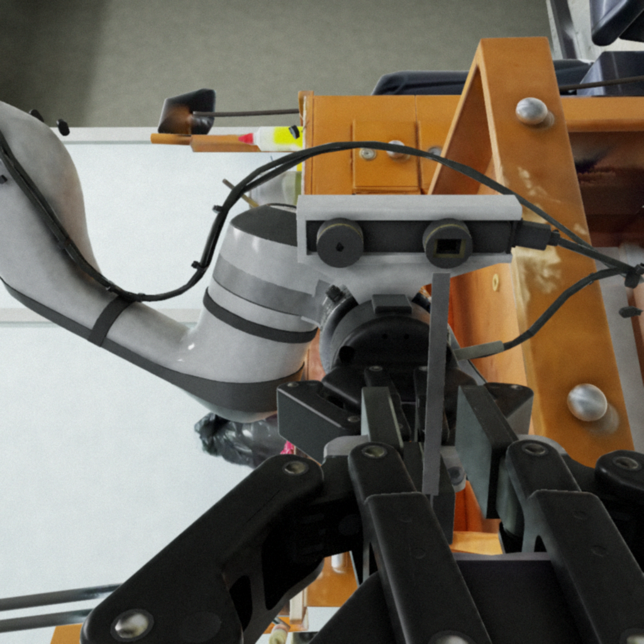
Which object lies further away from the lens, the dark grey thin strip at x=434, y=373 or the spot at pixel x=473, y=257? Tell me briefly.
The more distant is the spot at pixel x=473, y=257.
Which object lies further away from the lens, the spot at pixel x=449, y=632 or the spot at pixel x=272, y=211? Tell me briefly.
The more distant is the spot at pixel x=272, y=211.
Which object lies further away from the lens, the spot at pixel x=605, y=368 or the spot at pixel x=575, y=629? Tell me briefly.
The more distant is the spot at pixel x=605, y=368.
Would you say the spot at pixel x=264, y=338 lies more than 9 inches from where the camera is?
yes
